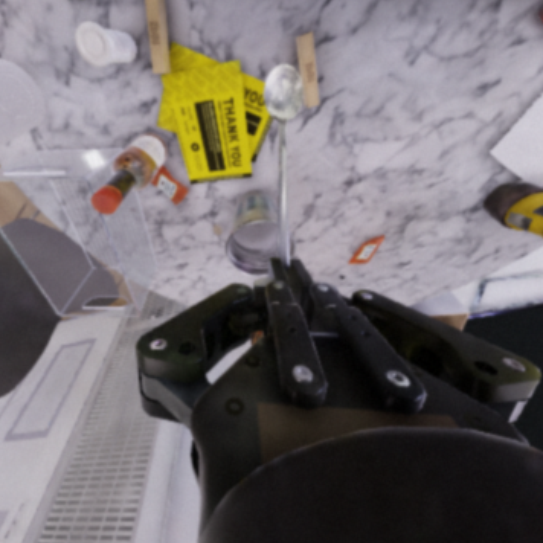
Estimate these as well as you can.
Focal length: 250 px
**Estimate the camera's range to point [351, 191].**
approx. 43.6 centimeters

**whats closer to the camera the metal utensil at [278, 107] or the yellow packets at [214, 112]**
the metal utensil

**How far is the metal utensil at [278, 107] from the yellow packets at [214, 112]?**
approx. 18.4 centimeters

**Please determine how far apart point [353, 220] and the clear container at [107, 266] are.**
approx. 49.4 centimeters

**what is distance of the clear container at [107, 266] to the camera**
approx. 48.0 centimeters

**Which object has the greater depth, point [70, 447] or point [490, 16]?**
point [70, 447]

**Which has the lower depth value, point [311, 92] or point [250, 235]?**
point [311, 92]

